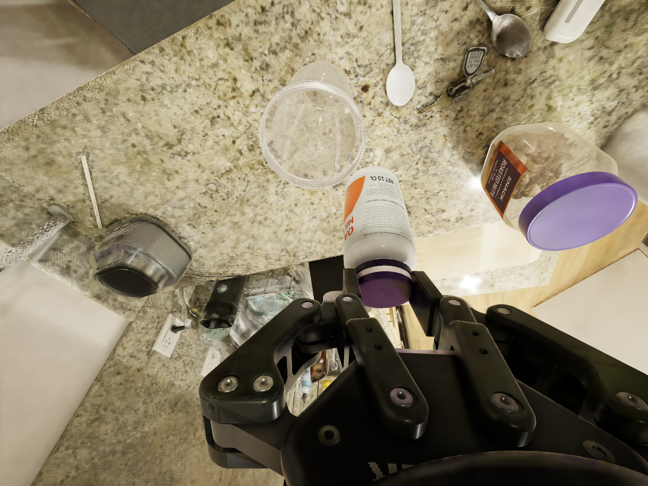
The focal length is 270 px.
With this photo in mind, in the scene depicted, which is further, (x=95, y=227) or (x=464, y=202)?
(x=95, y=227)

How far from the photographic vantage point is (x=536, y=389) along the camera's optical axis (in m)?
0.099

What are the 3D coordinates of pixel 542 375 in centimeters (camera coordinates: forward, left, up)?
(9.7, -8.0, -4.8)

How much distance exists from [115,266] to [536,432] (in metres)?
0.668

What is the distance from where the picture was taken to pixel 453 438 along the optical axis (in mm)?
63

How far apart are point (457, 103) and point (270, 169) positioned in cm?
32.6

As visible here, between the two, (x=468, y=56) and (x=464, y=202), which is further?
(x=464, y=202)

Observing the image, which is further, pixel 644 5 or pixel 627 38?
pixel 627 38

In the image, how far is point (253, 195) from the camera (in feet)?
1.774

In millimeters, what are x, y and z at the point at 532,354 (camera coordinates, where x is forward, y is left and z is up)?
(106, -83, -45)

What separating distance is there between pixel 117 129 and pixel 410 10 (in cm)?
48.9

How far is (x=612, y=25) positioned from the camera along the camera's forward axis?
0.329 m

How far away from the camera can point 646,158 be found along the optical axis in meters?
0.370

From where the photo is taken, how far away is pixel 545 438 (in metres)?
0.063

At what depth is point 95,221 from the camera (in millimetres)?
617

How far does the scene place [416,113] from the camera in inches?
16.26

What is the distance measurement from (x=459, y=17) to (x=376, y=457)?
45.4cm
